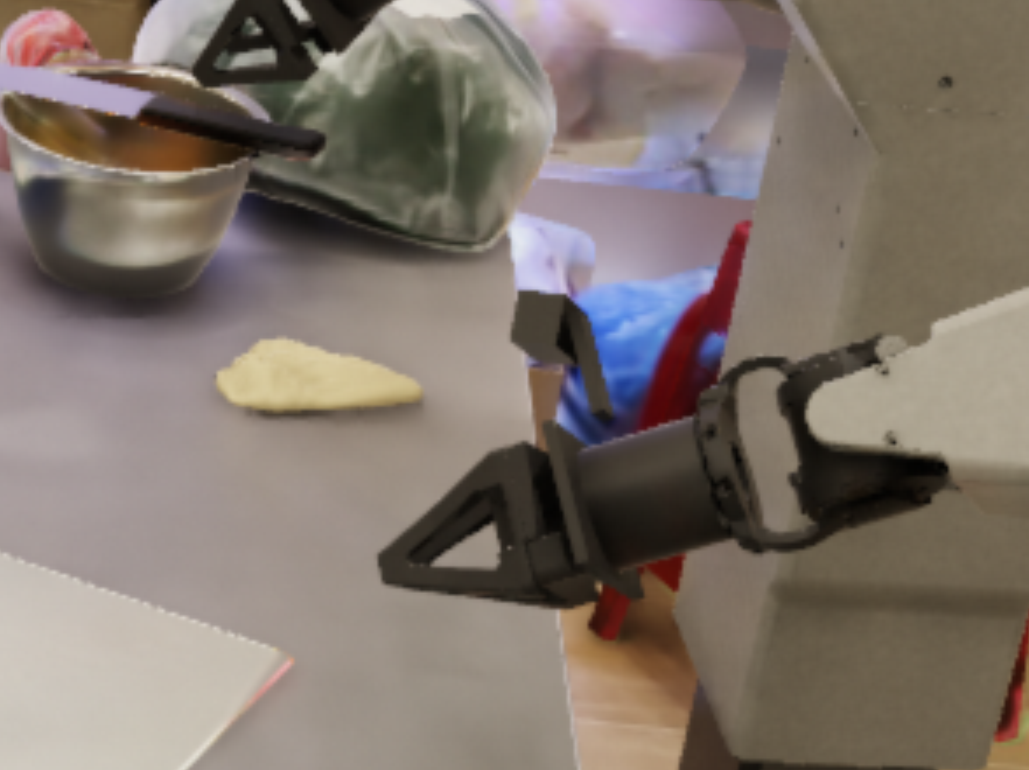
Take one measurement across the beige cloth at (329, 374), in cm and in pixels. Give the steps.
Real span: about 11.7 cm
Edge pixels: (214, 374), (405, 374)
Apparent span = 405 - 214 = 191 px
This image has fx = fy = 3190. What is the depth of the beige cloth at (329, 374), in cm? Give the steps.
Distance from the camera = focal length * real span / apparent span = 3190 * 11.7 / 191 = 195.4 cm
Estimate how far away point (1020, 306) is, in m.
1.332
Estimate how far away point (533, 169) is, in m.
2.201
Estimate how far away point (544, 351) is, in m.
1.448
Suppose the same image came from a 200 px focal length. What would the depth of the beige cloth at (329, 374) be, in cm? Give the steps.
Distance from the camera = focal length * real span / apparent span = 200 * 11.7 / 191 = 12.3 cm
